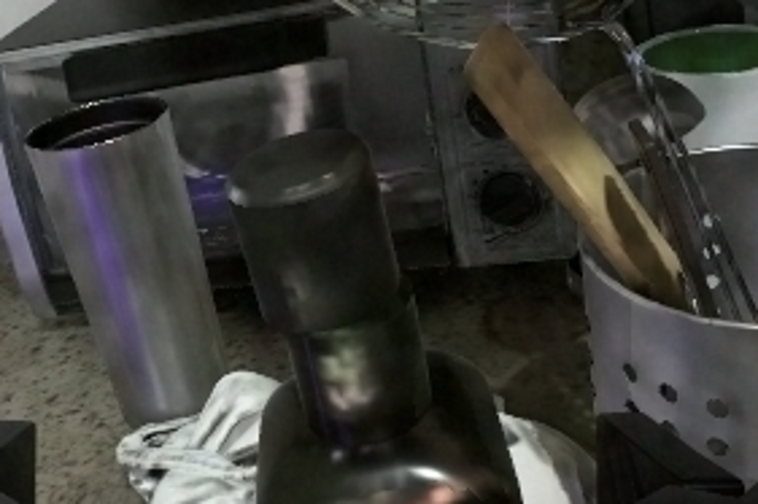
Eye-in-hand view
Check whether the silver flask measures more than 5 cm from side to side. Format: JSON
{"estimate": true}
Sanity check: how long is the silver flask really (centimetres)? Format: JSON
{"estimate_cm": 19.3}
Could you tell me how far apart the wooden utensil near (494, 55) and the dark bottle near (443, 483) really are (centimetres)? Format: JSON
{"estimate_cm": 12.4}
